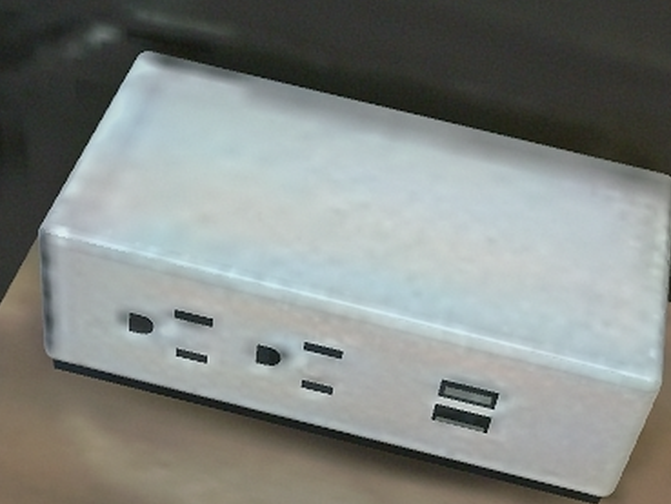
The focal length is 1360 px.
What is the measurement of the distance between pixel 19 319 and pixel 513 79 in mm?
138

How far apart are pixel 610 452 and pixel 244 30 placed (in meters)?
0.14

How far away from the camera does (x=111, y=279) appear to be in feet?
0.99

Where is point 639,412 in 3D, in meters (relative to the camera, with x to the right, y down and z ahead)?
(0.066, 0.035, 0.293)

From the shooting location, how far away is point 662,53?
0.33 m

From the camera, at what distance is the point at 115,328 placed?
31.3 centimetres

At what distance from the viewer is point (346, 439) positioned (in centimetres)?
32.5

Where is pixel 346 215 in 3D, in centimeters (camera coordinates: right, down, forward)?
(0.3, -0.8, 31.1)

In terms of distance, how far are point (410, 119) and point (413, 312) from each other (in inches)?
2.57

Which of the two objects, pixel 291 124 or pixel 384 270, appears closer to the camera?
pixel 384 270

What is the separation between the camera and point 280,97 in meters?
0.34

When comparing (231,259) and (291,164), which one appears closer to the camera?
(231,259)

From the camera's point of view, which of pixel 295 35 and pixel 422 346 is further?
pixel 295 35

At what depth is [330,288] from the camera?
294 mm

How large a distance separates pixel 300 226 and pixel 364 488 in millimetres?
64

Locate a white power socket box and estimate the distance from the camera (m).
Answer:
(306, 317), 0.296 m

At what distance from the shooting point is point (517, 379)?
295mm

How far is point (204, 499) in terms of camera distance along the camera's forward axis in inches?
12.24
